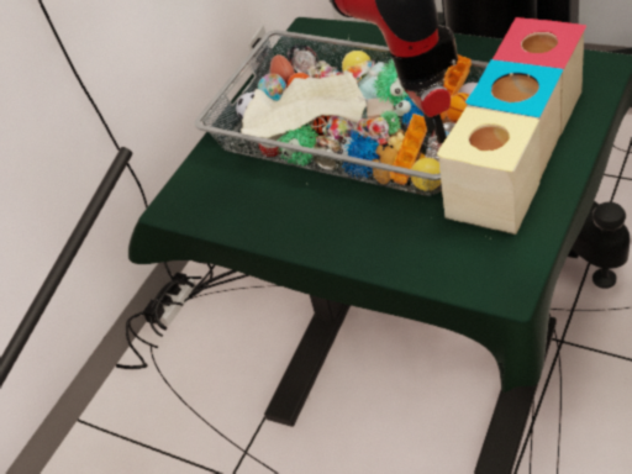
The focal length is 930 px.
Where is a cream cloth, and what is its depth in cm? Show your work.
Pixel: (275, 119)
Endpoints: (244, 114), (361, 93)
Size in pixels = sqrt((361 - 244)**2 + (114 - 93)**2) = 119 px
Real size ~ 23.2 cm
Distance from the camera = focal length * real size / size in pixels = 930 * 23.2 / 119 = 181.3 cm
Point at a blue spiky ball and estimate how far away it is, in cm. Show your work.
Pixel: (363, 149)
Endpoints: (341, 141), (376, 148)
Size in pixels = sqrt((376 - 341)**2 + (148 - 141)**2) = 36 px
Real size ~ 6.6 cm
Distance from the camera = focal length * real size / size in pixels = 930 * 6.6 / 36 = 170.5 cm
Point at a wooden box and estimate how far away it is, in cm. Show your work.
Pixel: (486, 191)
Endpoints: (478, 225), (497, 112)
Size in pixels = sqrt((497 - 478)**2 + (225 - 112)**2) = 115 px
Real size ~ 19.3 cm
Distance from the camera = focal length * real size / size in pixels = 930 * 19.3 / 115 = 156.1 cm
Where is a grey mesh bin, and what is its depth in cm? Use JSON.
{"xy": [421, 174], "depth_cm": 160.3}
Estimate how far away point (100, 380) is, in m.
2.44
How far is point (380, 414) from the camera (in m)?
2.24
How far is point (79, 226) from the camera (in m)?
1.04
